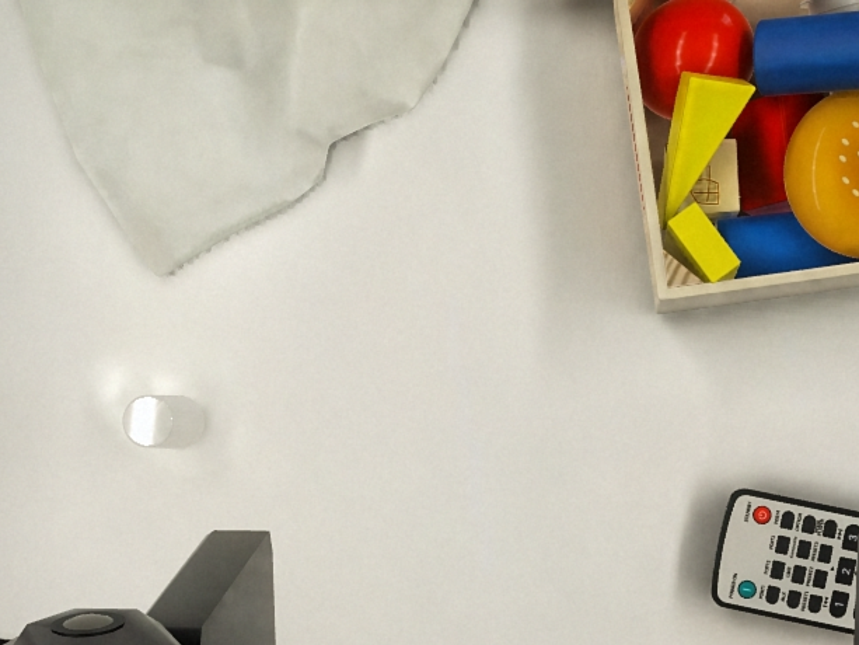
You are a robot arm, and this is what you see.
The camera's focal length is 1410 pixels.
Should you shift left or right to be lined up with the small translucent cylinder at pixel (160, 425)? Left.
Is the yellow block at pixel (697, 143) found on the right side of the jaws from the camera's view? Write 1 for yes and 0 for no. 1
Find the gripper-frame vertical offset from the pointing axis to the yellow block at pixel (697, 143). Up 63 millimetres.
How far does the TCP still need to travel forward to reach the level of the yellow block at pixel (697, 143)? ~387 millimetres.
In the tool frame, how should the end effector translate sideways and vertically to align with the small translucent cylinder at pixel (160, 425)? Left 154 millimetres / down 49 millimetres.
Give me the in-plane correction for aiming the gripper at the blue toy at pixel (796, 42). Right 98 millimetres / up 101 millimetres.
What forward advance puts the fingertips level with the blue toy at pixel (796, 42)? ~392 millimetres.
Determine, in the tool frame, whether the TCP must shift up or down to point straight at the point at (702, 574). Down.
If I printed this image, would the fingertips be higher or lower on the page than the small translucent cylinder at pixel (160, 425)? Lower.
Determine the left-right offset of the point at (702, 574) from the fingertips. Right 71 millimetres.
